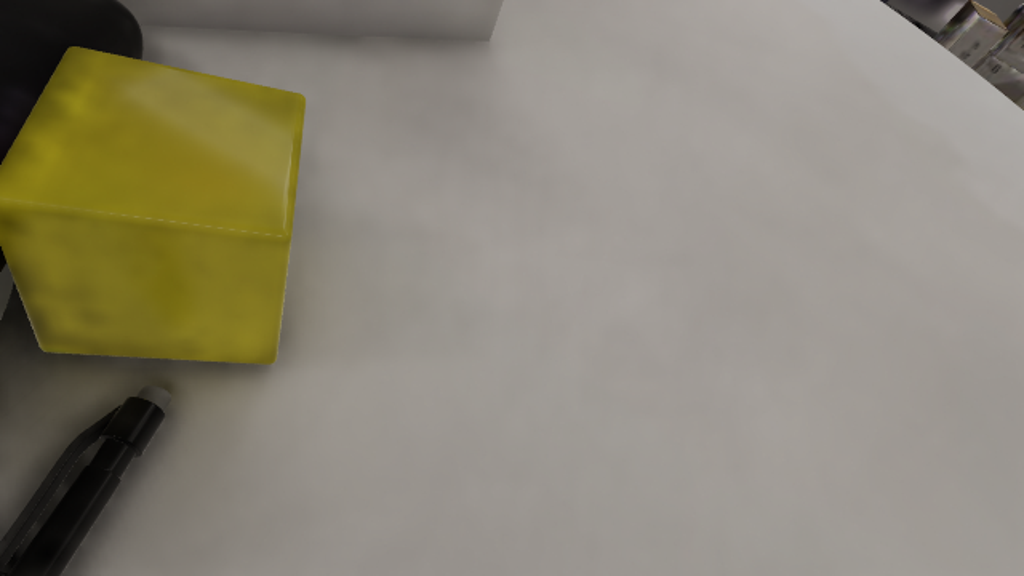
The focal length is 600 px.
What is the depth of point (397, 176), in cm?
21.5
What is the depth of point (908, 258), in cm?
31.5
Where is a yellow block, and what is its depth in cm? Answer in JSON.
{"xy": [93, 184], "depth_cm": 11.0}
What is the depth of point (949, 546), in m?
0.195
